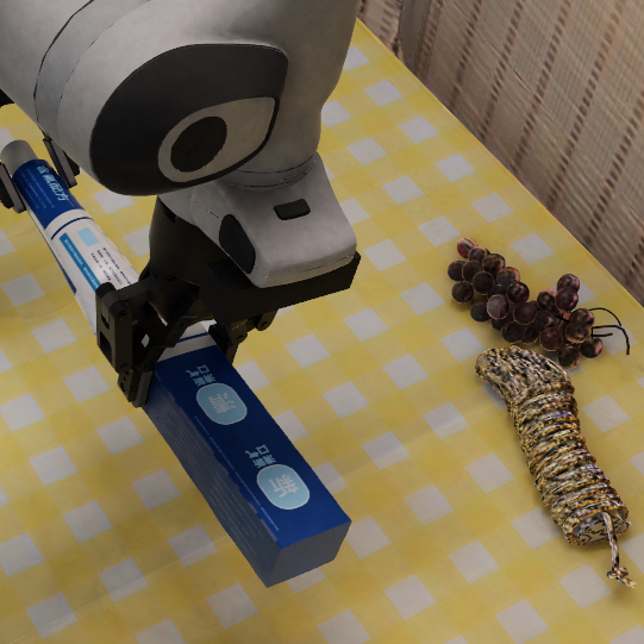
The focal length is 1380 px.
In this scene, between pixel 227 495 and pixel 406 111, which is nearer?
pixel 227 495

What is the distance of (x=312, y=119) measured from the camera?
746 mm

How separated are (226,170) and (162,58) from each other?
0.251 ft

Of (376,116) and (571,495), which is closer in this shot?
(571,495)

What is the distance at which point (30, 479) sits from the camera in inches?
38.77

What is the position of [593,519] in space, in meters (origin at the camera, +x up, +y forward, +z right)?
(-0.139, 0.979, 0.190)

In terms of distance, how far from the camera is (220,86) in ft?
2.126

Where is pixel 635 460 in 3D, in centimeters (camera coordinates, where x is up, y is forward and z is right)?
(-10.4, 104.8, 23.4)

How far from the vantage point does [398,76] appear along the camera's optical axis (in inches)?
51.32

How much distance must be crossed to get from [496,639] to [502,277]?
30.6 cm

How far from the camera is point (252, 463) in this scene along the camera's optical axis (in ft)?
2.763

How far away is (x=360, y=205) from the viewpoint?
1194 millimetres

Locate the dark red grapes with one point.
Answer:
(554, 313)

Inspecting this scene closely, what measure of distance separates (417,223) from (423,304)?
90mm

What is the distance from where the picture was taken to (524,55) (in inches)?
54.36

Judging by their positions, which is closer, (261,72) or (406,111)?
(261,72)

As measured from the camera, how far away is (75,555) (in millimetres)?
949
